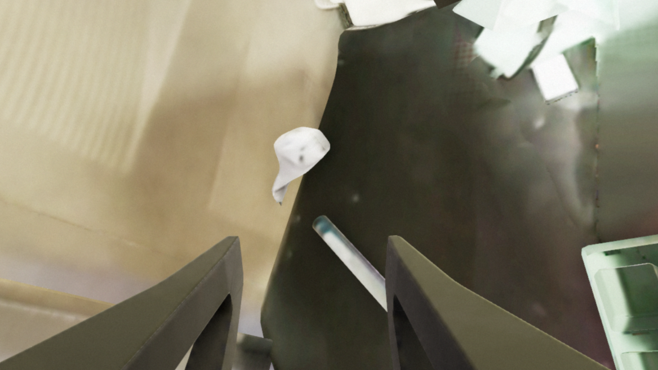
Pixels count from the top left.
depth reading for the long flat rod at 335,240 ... 236mm
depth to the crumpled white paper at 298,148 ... 257mm
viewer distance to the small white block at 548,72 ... 216mm
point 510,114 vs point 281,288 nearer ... Point 510,114
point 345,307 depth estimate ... 232mm
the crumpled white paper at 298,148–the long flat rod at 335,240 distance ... 54mm
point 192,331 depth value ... 82mm
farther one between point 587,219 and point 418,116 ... Point 418,116
